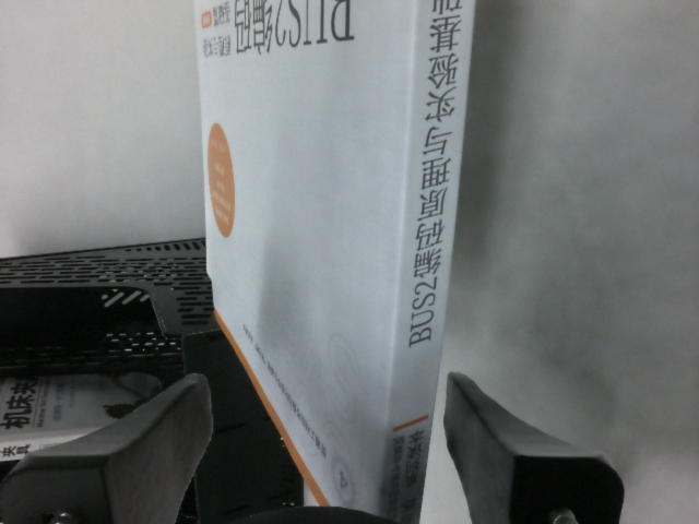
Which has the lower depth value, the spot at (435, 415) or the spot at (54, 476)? The spot at (54, 476), it seems.
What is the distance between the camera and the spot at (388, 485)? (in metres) Approximately 0.128 m.
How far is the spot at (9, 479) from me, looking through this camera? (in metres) I'd say 0.109 m.
